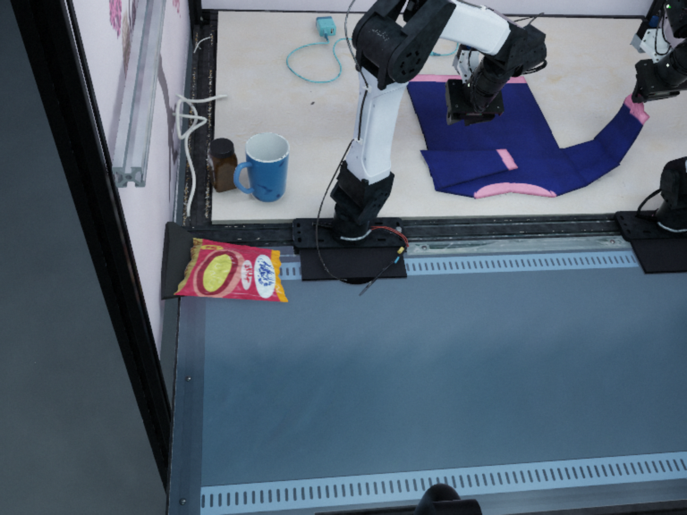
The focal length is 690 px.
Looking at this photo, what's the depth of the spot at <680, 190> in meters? roughly 1.21 meters
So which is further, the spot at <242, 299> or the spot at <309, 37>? the spot at <309, 37>
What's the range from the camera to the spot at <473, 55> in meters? roughly 1.26 meters
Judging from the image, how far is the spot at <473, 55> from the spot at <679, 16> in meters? roughly 0.35 meters
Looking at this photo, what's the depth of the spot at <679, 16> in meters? roughly 1.17 meters
